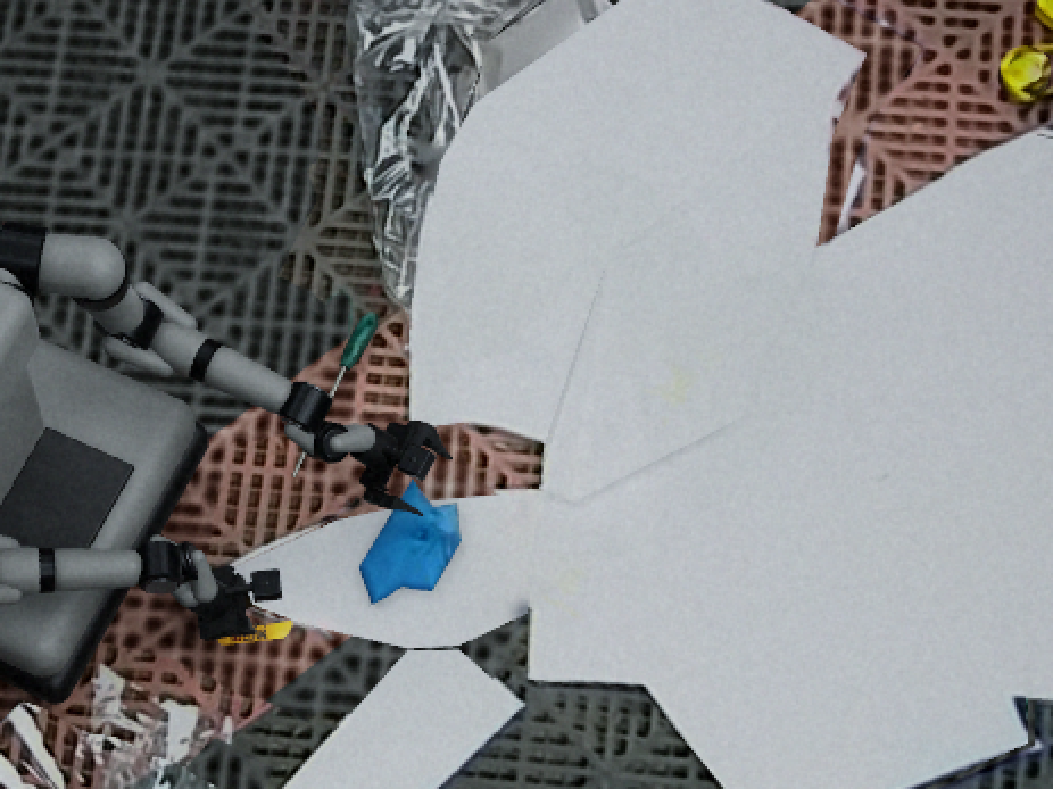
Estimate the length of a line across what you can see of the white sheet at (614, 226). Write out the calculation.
True span: about 58.9 cm
Opposite edges: (446, 153), (791, 304)
Span in the image = sqrt((791 - 446)^2 + (304 - 153)^2) = 377 px
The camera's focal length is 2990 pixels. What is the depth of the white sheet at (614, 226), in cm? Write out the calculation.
Distance = focal length * true span / span in the image = 2990 * 58.9 / 377 = 467.1 cm
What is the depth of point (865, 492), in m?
4.47
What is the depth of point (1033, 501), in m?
4.44
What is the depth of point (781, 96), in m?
4.62
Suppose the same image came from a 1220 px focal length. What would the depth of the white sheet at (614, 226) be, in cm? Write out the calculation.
Distance = focal length * true span / span in the image = 1220 * 58.9 / 377 = 190.6 cm
